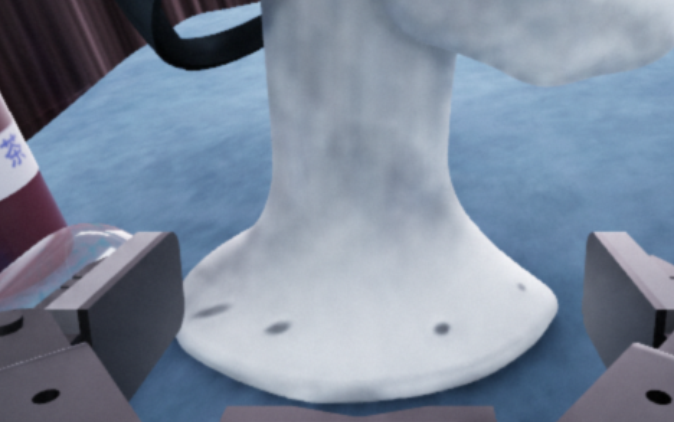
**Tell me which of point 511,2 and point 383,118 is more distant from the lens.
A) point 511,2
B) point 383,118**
B

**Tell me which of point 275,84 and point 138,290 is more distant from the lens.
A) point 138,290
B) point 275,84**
B

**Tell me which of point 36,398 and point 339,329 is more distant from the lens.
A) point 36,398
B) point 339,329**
B

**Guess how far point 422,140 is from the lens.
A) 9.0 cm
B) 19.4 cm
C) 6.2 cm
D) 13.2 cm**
B

